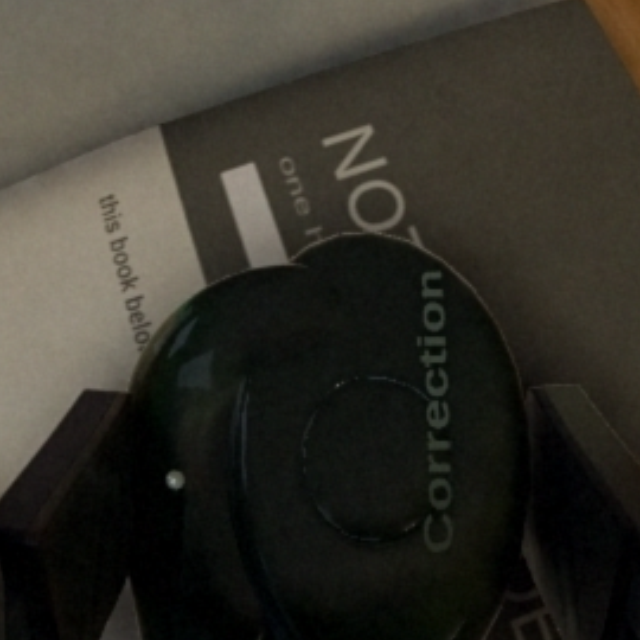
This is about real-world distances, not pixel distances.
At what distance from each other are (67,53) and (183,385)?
4.8 cm

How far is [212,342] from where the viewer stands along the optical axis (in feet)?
0.302

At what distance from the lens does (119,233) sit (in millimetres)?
119

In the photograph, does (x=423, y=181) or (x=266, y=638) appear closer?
(x=266, y=638)

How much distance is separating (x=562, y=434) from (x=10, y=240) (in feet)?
0.301

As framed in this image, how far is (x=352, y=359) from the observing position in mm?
90

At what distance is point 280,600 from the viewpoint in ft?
0.272

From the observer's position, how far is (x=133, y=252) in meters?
0.118

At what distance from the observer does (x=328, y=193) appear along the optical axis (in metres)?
0.119

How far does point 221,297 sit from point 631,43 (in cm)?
10.0

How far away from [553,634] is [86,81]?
0.107 metres

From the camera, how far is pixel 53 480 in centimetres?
7.1

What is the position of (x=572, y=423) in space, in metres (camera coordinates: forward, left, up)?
(0.083, -0.029, -0.012)

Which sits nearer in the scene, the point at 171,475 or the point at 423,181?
the point at 171,475

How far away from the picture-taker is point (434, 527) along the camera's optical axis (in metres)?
0.084

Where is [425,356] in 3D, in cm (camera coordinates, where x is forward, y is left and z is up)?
(8.9, -1.3, -0.4)
